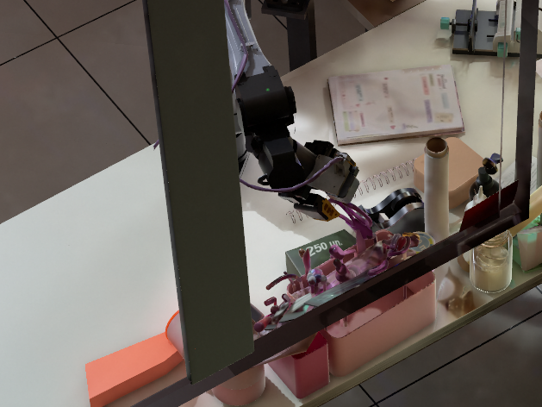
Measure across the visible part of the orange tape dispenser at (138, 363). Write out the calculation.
Real size ≈ 6.8 cm
Opposite edges: (128, 346), (149, 382)
Size in the image = √((149 - 128)² + (382 - 346)²) = 42 px
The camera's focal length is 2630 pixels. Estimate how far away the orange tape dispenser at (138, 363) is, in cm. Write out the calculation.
Depth = focal length · real size / size in the image = 2630 · 6.8 / 42 = 425.8 cm
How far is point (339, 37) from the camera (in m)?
5.72
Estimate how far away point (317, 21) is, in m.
5.76
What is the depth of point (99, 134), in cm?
557.1
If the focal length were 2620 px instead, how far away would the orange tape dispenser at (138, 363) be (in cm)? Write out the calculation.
Depth = focal length · real size / size in the image = 2620 · 6.8 / 42 = 424.2 cm
